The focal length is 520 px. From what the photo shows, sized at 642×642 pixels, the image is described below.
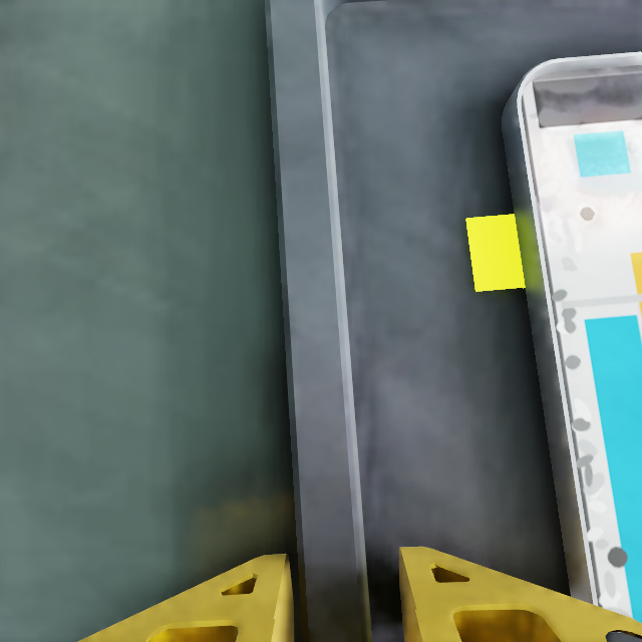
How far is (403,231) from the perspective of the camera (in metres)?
0.10

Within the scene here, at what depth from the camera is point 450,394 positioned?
9.3 centimetres

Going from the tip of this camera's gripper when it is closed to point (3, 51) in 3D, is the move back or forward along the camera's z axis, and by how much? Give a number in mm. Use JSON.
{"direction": "forward", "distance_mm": 21}

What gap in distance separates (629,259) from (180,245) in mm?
83

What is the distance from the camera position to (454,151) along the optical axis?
0.328 ft

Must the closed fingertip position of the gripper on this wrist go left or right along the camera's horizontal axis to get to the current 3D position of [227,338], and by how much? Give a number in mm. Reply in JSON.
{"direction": "left", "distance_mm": 22}

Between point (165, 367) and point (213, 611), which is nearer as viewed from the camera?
point (213, 611)

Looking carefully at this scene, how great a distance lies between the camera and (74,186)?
0.10 metres

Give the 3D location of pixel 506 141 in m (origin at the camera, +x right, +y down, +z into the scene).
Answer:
(0.035, -0.034, 0.098)

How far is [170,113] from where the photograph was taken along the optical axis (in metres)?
0.11

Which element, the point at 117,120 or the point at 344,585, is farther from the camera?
the point at 117,120

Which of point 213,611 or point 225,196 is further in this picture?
point 225,196

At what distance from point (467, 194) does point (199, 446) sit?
0.229 ft

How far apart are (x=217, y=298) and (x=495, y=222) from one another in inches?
2.16

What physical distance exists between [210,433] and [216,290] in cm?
2.7

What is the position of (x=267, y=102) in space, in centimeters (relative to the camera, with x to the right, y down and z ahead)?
(-1.1, -4.5, 10.6)

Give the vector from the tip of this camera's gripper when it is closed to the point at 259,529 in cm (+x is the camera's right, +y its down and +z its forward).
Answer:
(-1.5, -0.4, 0.7)

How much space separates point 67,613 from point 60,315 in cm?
5.4

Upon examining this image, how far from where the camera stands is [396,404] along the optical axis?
0.305 feet

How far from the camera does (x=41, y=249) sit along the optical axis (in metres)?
0.10

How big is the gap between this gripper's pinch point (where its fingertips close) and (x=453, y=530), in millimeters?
20

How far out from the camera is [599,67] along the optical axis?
0.315ft

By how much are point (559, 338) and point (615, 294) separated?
1.3cm

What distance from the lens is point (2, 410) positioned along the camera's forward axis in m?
0.10

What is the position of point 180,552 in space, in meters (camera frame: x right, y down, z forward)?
(-0.026, 0.042, 0.094)
